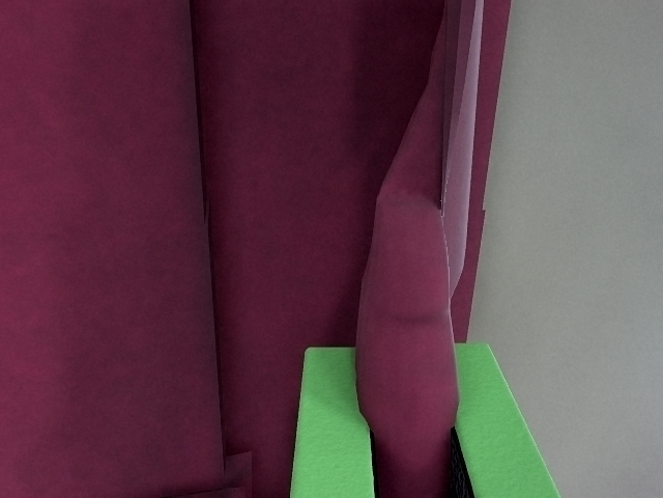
1. Quick one: depth of the spot at pixel column 16, row 267 (centimeters)? Format: JSON
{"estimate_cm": 10.4}
2. how much further is the spot at pixel column 518, row 93 than the spot at pixel column 253, row 39 from the cam
Measure in centimeters. Format: JSON
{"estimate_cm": 3.7}
3. camera to the spot at pixel column 597, row 93 distance pls
Measure in centimeters. Format: JSON
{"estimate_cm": 16.1}
4. Please tell me whether the spot at pixel column 438, row 21 or the spot at pixel column 173, row 18 is farther from the camera. Format: JSON
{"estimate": "spot at pixel column 438, row 21"}
